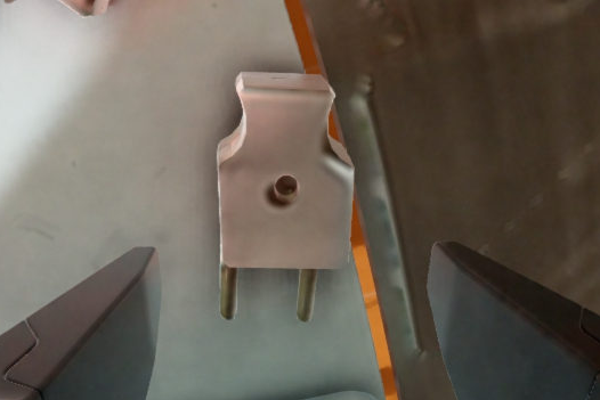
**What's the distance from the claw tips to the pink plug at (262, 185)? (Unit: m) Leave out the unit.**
0.026

